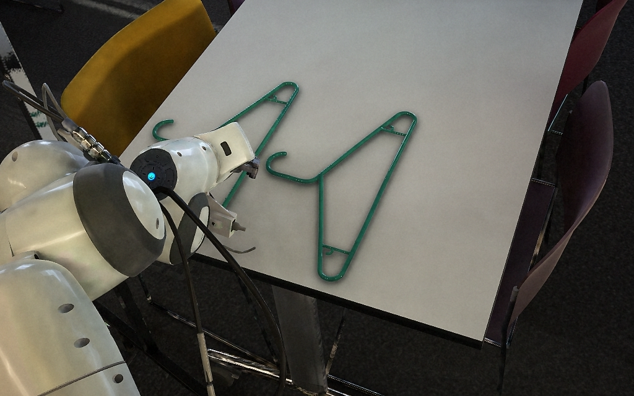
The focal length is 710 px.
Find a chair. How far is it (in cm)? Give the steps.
Location: (592, 166)
Edge pixels: (488, 344), (609, 97)
Apparent size = √((609 - 488)² + (344 - 97)²) = 275 px
Physical size ≈ 53.3 cm
Depth = focal length × physical size / apparent size = 710 × 53.3 / 275 = 137.6 cm
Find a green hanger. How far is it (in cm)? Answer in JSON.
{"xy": [277, 154], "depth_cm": 133.0}
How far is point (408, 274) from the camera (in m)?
1.141
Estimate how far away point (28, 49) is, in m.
2.874
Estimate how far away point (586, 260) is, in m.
2.014
